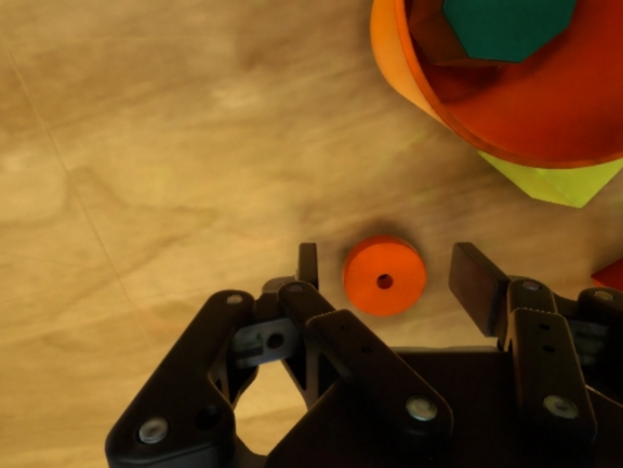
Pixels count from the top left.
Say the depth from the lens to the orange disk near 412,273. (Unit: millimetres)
176 millimeters
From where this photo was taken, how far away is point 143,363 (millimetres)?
201 millimeters
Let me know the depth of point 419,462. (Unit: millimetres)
70 millimeters
